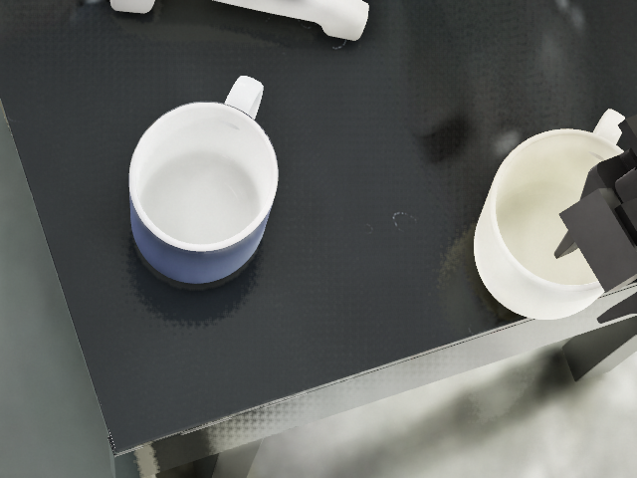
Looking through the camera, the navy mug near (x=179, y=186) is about 1.2 m away.
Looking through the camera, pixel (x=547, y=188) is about 1.2 m away.
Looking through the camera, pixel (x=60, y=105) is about 1.2 m away.
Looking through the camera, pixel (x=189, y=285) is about 1.2 m away.
